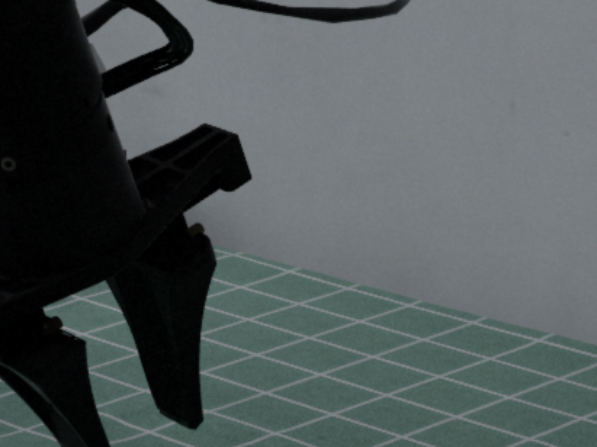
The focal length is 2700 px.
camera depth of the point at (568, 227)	5 ft
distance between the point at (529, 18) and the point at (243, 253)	1 ft
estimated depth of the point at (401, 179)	5 ft
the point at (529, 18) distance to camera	5 ft
